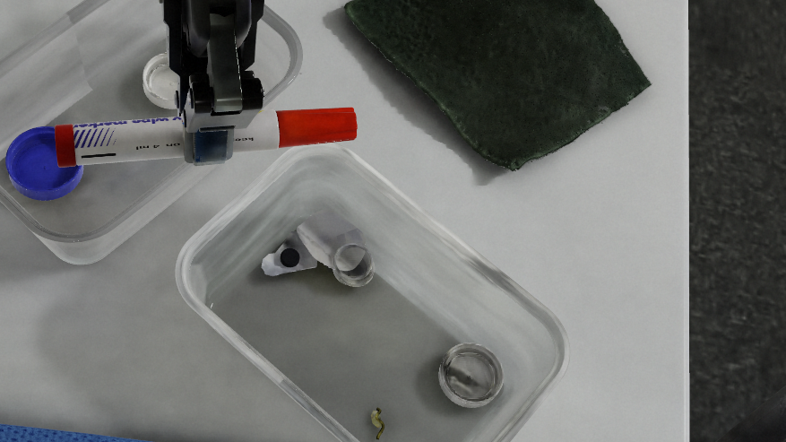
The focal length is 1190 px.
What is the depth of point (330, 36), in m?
0.699
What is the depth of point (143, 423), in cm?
57.3
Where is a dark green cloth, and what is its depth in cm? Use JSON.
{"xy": [507, 46], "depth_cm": 68.3}
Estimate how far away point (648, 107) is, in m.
0.698
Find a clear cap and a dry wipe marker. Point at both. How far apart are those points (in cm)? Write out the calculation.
Clear cap: at (461, 366), depth ≈ 60.1 cm
Dry wipe marker: at (164, 143), depth ≈ 52.7 cm
Offset in the image plane ≈ 17.8 cm
Depth offset = 60.1 - 52.7 = 7.4 cm
Total distance = √(offset in the image plane² + depth offset²) = √(17.8² + 7.4²) = 19.3 cm
